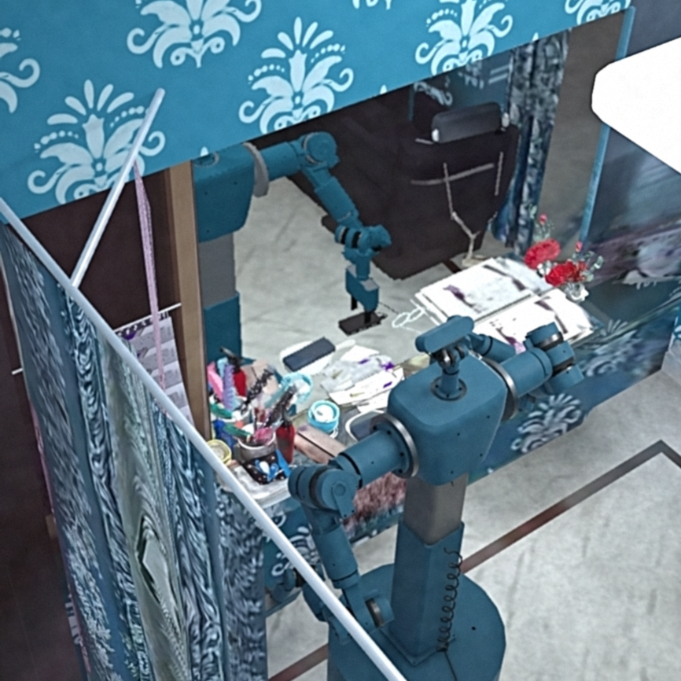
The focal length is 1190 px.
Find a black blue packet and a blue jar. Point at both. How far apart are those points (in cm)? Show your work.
Black blue packet: at (256, 467), depth ≈ 342.2 cm
Blue jar: at (318, 414), depth ≈ 362.2 cm
Offset across the image ≈ 21.7 cm
Depth offset = 362.2 − 342.2 = 20.0 cm
Distance = √(offset across the image² + depth offset²) = √(21.7² + 20.0²) = 29.5 cm
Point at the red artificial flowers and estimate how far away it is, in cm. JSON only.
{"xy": [572, 267], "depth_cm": 402.6}
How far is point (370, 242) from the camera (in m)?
3.401
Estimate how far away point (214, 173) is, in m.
2.877
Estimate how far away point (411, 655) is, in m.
3.649
